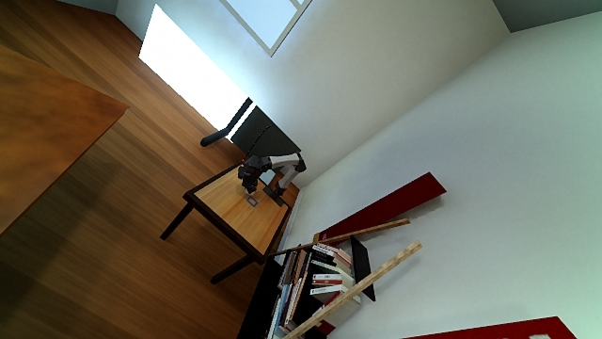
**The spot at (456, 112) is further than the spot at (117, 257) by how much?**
294 mm

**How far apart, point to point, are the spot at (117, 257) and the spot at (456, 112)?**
2419 mm

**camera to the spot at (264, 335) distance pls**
848 mm

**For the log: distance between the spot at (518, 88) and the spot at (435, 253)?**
1138 mm

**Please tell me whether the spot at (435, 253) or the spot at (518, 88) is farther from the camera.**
the spot at (518, 88)

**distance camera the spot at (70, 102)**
781 mm

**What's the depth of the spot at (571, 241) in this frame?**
514 mm

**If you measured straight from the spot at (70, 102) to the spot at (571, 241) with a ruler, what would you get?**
1862 mm

